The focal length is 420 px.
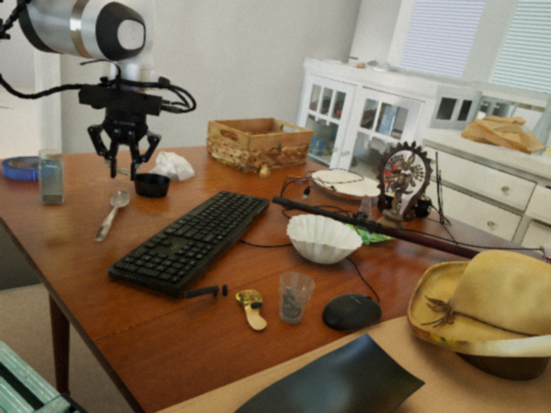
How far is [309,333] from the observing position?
1.998ft

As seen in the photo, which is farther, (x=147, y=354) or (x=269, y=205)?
(x=269, y=205)

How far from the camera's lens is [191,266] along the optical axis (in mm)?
683

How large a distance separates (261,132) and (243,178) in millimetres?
355

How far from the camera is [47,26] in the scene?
0.642m

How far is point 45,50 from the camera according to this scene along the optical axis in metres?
0.688

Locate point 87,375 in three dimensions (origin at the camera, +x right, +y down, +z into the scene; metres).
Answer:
(-0.641, 0.576, 1.422)

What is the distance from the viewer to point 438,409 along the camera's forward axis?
0.512 meters

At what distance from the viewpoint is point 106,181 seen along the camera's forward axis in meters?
1.029

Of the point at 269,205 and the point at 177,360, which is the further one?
the point at 269,205

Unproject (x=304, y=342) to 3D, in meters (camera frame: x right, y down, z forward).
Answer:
(0.041, 0.192, 0.589)

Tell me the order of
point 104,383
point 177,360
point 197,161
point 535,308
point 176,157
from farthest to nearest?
point 104,383 → point 197,161 → point 176,157 → point 535,308 → point 177,360

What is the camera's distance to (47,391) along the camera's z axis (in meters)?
0.362

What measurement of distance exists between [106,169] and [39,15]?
51.0 centimetres

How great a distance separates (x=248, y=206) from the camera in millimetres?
960

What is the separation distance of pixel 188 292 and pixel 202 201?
0.435 meters

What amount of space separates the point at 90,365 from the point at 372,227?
1142mm
